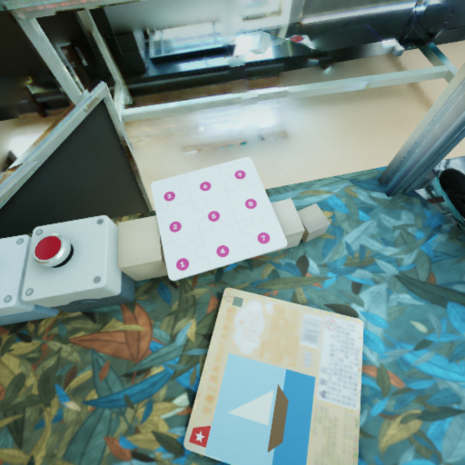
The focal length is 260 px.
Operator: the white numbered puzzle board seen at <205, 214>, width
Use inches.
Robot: ~4.7 inches.
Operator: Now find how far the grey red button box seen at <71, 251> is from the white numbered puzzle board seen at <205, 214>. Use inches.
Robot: ~5.1 inches.
